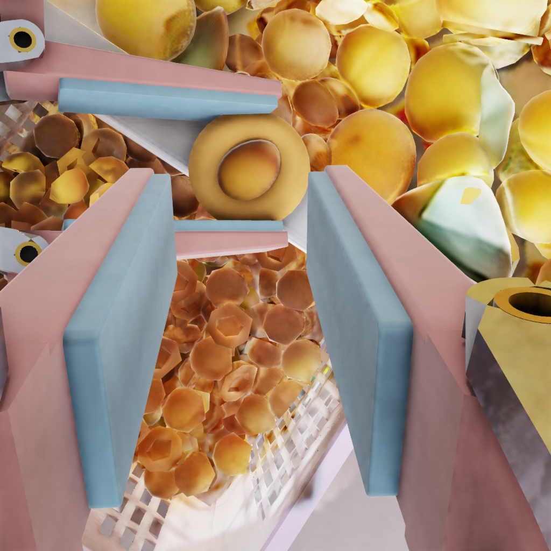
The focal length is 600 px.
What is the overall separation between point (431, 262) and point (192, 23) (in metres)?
0.198

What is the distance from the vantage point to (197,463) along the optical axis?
48.6cm

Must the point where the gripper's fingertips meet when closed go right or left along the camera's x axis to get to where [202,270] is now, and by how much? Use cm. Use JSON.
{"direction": "left", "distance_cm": 5.5}

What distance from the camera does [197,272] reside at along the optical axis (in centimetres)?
49.7

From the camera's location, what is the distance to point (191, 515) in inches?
20.53

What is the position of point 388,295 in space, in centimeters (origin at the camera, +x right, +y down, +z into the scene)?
(1.1, 0.2, 5.8)

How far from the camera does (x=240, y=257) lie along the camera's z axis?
0.525m

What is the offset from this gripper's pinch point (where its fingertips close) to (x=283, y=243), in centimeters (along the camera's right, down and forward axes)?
(0.9, 0.0, 6.3)

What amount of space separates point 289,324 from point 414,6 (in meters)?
0.304

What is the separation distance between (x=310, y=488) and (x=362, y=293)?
35.2cm

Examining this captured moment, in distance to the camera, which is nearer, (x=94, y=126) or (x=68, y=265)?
(x=68, y=265)

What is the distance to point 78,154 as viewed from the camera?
0.470 meters

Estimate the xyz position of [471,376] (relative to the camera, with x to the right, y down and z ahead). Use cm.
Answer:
(1.3, 0.7, 4.1)

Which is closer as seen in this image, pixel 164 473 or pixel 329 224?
pixel 329 224

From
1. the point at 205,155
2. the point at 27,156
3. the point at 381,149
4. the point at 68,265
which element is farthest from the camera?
the point at 27,156

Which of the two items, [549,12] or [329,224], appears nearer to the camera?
[329,224]

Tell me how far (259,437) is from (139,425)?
547 mm

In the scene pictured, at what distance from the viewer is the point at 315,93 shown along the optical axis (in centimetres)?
22.8

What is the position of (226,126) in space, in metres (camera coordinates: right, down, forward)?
(-0.014, -0.044, 0.178)

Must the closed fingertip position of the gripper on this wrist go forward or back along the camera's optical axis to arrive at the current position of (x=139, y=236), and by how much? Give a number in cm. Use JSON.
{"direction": "back", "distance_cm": 3.4}

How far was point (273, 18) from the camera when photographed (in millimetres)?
226

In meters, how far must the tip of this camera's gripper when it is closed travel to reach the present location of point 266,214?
0.070

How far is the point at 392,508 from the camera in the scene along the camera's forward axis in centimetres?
64.7

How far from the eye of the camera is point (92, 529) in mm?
409

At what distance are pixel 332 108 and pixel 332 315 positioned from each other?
0.537 feet

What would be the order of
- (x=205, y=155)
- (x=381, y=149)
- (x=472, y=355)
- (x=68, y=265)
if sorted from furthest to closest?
(x=381, y=149)
(x=205, y=155)
(x=68, y=265)
(x=472, y=355)

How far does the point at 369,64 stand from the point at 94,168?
0.285 metres
